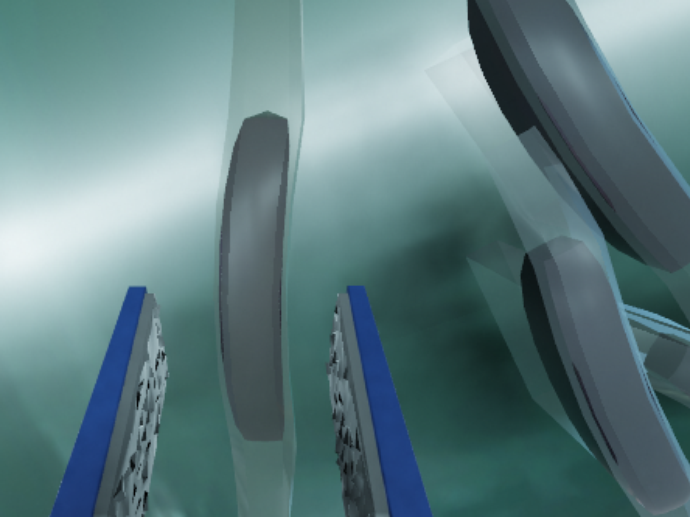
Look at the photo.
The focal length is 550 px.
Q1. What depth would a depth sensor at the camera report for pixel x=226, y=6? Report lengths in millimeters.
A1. 176 millimeters

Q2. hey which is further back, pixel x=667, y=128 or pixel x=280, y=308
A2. Pixel x=667, y=128

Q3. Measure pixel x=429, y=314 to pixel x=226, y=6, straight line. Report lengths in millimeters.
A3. 125 millimeters

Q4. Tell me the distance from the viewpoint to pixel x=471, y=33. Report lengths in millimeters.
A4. 144 millimeters

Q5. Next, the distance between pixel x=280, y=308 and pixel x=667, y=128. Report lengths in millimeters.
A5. 152 millimeters

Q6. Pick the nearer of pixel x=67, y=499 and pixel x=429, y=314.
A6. Pixel x=67, y=499

